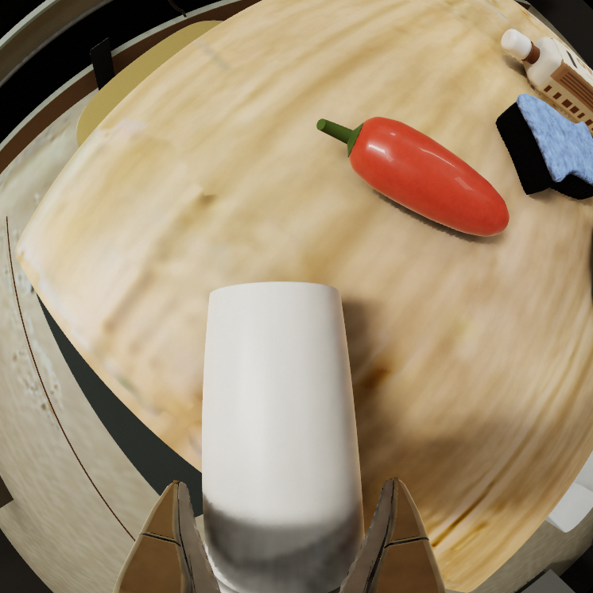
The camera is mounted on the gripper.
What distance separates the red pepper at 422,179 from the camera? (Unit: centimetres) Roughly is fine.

13

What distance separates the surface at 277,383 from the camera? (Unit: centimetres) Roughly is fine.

10

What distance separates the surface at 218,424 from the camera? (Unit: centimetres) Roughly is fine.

10

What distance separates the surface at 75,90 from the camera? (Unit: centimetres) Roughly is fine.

60

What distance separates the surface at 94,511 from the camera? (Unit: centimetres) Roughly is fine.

59

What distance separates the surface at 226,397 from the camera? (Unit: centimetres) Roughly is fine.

10

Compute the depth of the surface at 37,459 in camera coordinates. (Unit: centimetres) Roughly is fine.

59

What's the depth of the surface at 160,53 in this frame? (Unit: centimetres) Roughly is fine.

56

